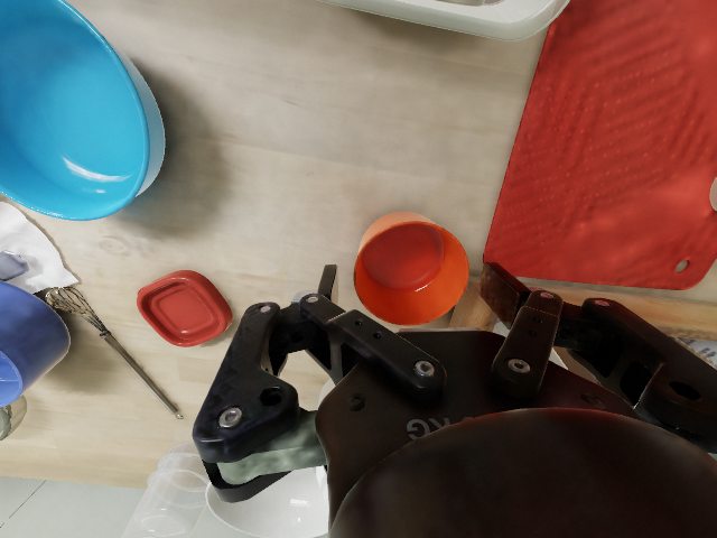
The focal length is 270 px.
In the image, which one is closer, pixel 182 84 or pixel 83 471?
pixel 182 84

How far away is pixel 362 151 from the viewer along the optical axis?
18.7cm

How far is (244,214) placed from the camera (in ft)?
0.674

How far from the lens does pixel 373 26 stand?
16.0 cm

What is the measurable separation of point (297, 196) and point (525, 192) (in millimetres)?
168

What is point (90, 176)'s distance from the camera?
18.8 centimetres

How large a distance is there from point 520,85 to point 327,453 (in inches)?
8.81

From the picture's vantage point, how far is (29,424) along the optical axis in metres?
0.301

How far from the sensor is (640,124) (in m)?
0.177

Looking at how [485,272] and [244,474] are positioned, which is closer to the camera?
[244,474]

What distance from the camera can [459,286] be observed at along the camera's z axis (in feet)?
0.580

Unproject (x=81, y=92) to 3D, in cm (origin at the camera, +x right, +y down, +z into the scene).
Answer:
(-17.7, -11.2, 17.0)

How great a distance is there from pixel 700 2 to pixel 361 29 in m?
0.194

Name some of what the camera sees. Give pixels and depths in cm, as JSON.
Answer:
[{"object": "orange cup", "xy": [415, 280], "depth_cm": 21.4}, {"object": "red lid", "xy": [195, 302], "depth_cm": 23.0}, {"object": "small clear plastic container", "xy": [189, 452], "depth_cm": 30.0}, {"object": "small metal whisk", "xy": [127, 356], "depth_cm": 25.7}]

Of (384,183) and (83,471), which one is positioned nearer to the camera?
(384,183)

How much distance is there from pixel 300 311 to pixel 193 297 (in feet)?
0.547

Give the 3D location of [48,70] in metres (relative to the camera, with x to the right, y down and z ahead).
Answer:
(-0.192, -0.123, 0.165)

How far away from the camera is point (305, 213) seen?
20.5 cm
